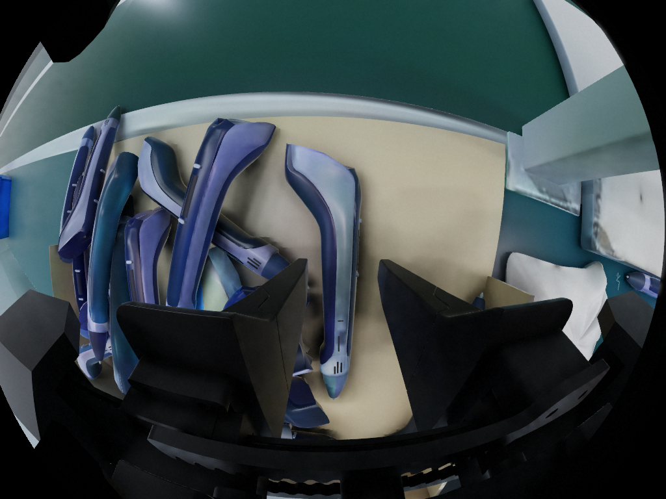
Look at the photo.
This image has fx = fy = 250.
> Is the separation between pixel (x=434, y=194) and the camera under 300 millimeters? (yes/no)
yes
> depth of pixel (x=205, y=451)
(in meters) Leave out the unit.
0.024
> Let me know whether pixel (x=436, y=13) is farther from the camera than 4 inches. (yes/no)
yes
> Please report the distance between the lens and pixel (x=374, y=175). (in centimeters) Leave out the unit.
15.9
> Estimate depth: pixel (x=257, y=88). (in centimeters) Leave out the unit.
16.8
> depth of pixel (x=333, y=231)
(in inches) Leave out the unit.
5.6
